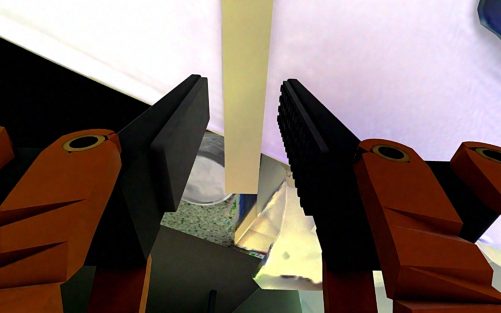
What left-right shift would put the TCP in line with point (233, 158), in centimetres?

0.9 left

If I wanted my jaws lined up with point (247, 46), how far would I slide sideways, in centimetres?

0.2 right

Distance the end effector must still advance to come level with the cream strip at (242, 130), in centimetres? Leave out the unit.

2.8

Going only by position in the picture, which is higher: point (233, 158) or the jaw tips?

The jaw tips.

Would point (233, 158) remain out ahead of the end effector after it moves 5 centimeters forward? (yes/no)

No.

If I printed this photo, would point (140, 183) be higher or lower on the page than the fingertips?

Lower.

